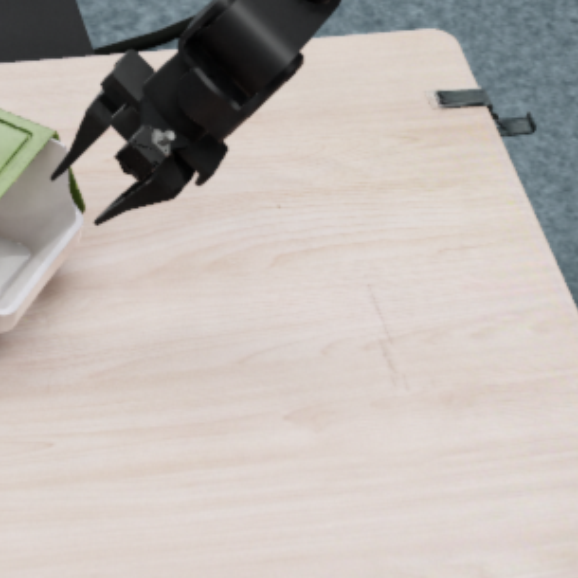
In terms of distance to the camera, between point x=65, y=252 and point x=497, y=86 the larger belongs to point x=497, y=86.
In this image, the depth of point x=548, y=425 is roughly 288 centimetres.
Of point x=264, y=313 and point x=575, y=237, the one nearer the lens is point x=264, y=313.
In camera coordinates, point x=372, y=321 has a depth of 294 centimetres.
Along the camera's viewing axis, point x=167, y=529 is 276 centimetres out.
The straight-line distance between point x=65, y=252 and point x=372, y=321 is 24 centimetres.
